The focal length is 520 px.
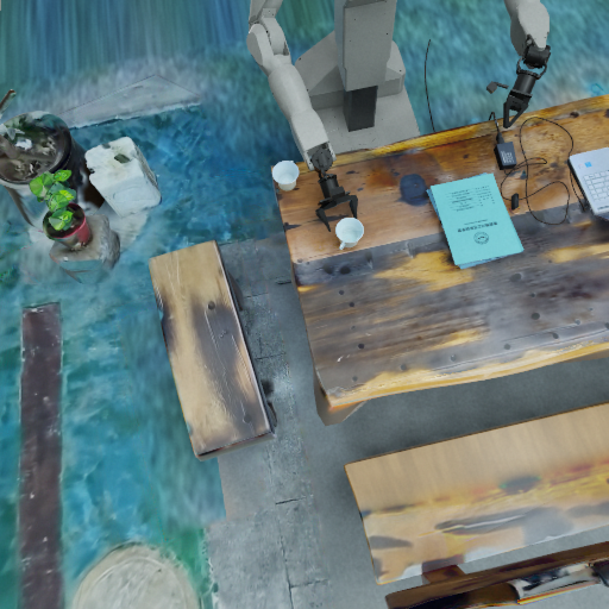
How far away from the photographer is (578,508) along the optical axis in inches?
65.19

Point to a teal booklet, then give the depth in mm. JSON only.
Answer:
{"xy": [462, 219], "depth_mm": 1667}

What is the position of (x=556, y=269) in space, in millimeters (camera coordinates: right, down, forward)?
(786, -110, 1615)

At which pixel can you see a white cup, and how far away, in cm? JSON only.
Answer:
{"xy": [355, 232], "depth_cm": 168.0}

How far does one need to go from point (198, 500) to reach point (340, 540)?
59.4 centimetres

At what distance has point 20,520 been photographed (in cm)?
211.8

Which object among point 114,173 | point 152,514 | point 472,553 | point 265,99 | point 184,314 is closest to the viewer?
point 472,553

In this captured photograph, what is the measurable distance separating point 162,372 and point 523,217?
1.587m

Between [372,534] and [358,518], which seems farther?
[358,518]

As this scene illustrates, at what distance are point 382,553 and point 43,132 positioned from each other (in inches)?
90.32

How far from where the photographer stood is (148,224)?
2547 mm

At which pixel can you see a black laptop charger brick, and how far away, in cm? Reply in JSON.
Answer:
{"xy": [506, 152], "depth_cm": 173.0}

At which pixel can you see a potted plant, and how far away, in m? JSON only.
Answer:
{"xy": [64, 224], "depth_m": 2.030}

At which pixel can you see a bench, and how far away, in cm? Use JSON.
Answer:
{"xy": [239, 408], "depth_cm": 183.7}

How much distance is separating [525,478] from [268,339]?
1.155 m

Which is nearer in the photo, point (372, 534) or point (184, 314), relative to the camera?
point (372, 534)

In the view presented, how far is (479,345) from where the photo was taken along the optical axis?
5.024ft

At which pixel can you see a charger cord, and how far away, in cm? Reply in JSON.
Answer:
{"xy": [516, 199], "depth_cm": 168.6}

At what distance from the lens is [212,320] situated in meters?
1.953

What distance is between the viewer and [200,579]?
2002 millimetres

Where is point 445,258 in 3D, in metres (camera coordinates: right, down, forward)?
(0.451, -0.147, 1.654)

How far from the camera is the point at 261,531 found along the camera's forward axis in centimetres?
204.6

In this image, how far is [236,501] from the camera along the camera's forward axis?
2.090 m
